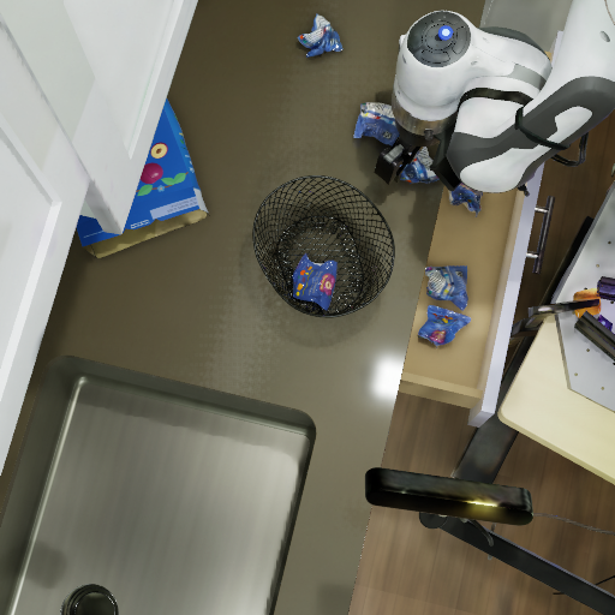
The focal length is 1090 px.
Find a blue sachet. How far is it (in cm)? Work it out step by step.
Position in the image: (441, 326)
Edge pixels: (436, 348), (450, 311)
Size in the image = √((450 − 436)² + (348 − 311)²) = 40 px
True size ≈ 6.4 cm
Distance = focal length × true size ÷ size in the image = 1090 × 6.4 ÷ 40 = 174.4 cm
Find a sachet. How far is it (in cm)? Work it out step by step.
Position in the image: (323, 285)
Edge pixels: (293, 275), (334, 286)
Size in the image = √((334 − 293)² + (286 − 275)²) = 42 px
True size ≈ 6.0 cm
Distance = focal length × true size ÷ size in the image = 1090 × 6.0 ÷ 42 = 155.7 cm
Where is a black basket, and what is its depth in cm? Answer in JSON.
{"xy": [281, 255], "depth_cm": 153.8}
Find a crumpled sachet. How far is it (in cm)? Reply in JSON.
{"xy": [320, 30], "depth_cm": 159.1}
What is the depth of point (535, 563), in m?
1.204
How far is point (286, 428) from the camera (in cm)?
166.9
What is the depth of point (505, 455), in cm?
231.2
